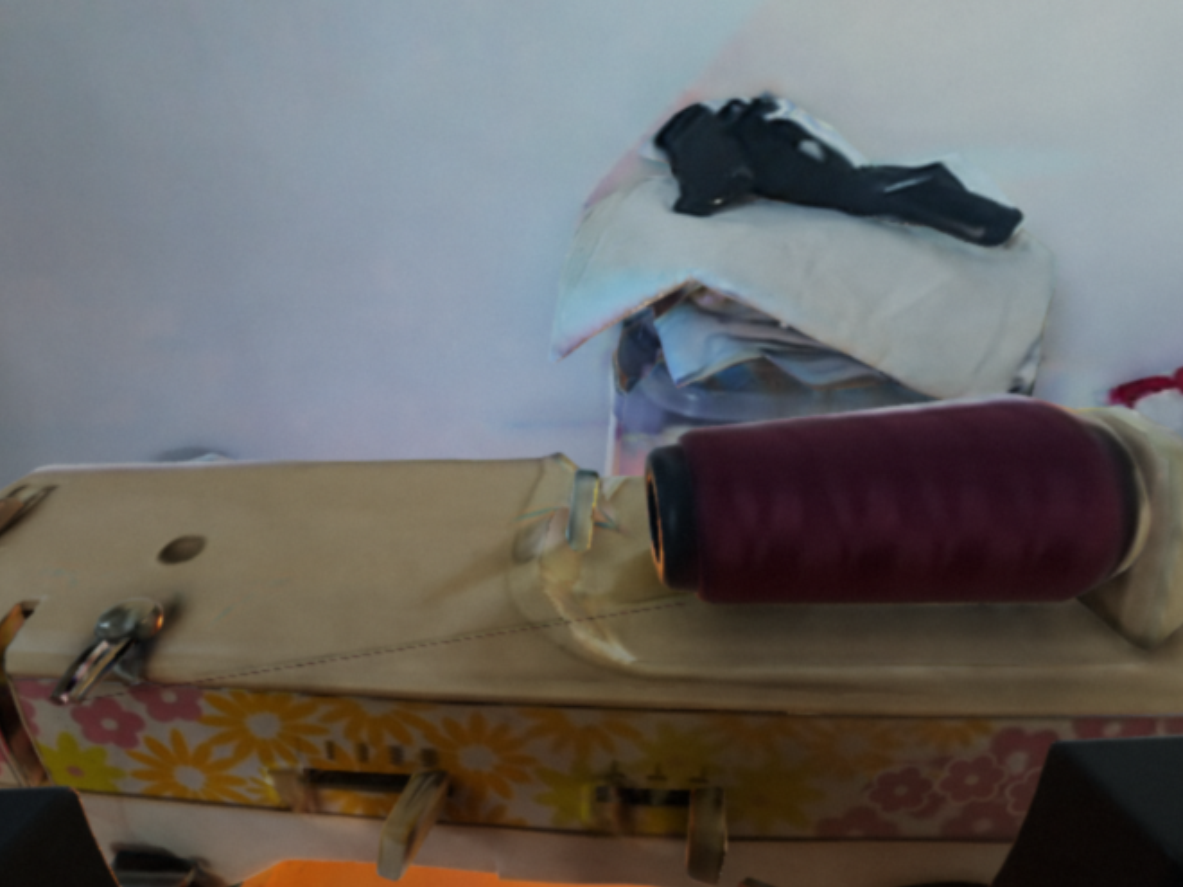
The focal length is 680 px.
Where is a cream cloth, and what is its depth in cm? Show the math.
Location: (806, 261)
Edge pixels: (562, 265), (1048, 310)
Span in pixels = sqrt((1048 - 562)^2 + (310 - 265)^2) = 488 px
Real span ≈ 26.0 cm
Distance = focal length * real span / span in pixels = 680 * 26.0 / 488 = 36.2 cm
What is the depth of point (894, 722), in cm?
14.7
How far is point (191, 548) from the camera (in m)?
0.172
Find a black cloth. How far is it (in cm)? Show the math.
Location: (708, 133)
Edge pixels: (660, 129), (1008, 197)
Span in pixels = sqrt((1008 - 660)^2 + (197 - 129)^2) = 355 px
Real span ≈ 20.9 cm
Distance = focal length * real span / span in pixels = 680 * 20.9 / 355 = 40.0 cm
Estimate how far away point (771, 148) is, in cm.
41.8
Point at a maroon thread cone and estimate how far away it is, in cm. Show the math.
Location: (914, 485)
Edge pixels: (646, 505), (1144, 496)
Span in pixels = sqrt((1144 - 646)^2 + (505 - 496)^2) = 498 px
Real span ≈ 12.0 cm
Distance = focal length * real span / span in pixels = 680 * 12.0 / 498 = 16.4 cm
